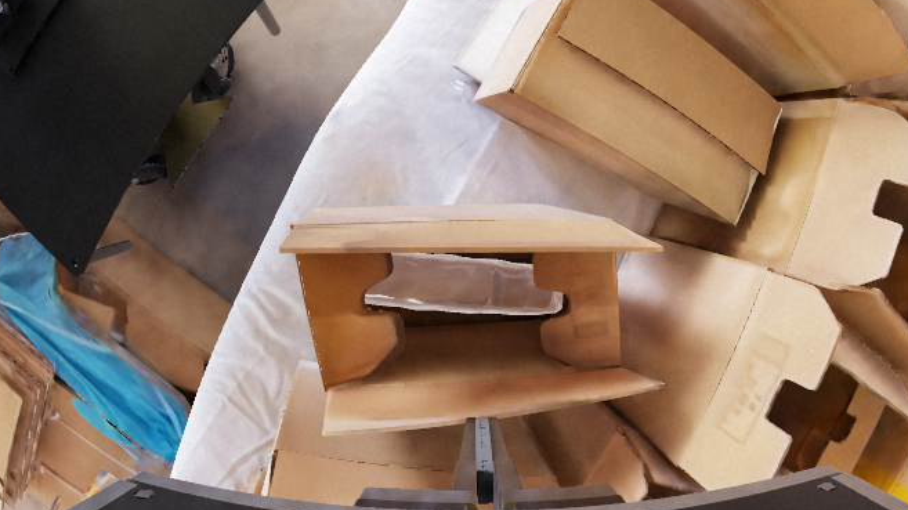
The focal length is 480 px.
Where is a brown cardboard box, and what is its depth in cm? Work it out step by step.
Location: (541, 358)
Endpoints: (309, 323), (618, 301)
Apparent size = √((618 - 309)² + (323 - 301)²) = 310 px
True size ≈ 17.3 cm
Distance from the camera = focal length · true size / apparent size = 480 · 17.3 / 310 = 26.8 cm
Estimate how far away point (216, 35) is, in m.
0.532
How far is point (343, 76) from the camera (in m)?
0.898
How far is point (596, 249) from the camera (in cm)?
20.4
